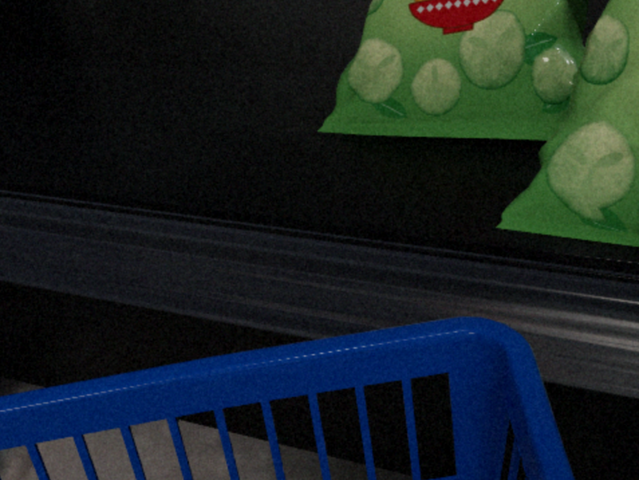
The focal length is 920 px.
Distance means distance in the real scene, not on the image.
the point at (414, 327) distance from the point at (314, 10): 355 mm
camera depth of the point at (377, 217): 429 mm
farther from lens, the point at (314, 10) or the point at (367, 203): the point at (314, 10)
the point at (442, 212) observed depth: 424 mm
